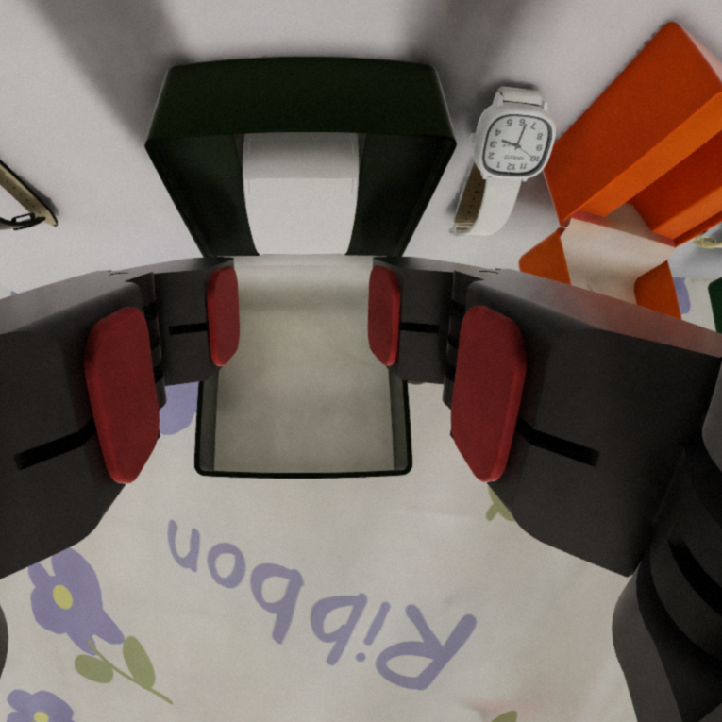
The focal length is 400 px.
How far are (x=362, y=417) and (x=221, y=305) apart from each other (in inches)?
4.40

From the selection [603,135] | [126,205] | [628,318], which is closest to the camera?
[628,318]

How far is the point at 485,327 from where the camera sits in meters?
0.077

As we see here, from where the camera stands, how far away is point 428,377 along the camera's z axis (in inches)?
5.31

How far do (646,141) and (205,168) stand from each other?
0.164 meters

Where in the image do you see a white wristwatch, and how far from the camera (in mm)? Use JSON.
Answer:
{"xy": [529, 133], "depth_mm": 131}

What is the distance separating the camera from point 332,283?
0.213 meters

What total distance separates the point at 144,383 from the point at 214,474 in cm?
10.4

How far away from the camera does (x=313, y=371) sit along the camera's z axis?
222 millimetres

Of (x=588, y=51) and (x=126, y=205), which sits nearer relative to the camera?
(x=588, y=51)

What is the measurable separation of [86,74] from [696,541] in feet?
0.653

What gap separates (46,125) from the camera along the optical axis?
4.46 inches

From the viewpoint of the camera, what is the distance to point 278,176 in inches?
5.04

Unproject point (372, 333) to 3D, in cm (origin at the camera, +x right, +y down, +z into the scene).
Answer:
(0.4, -1.1, 15.6)

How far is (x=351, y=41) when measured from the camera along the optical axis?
10.5 centimetres

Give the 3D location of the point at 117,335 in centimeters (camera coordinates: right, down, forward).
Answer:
(-4.5, -0.4, 6.5)

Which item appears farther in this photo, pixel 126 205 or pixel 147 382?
pixel 126 205

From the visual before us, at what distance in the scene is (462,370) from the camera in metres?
0.089
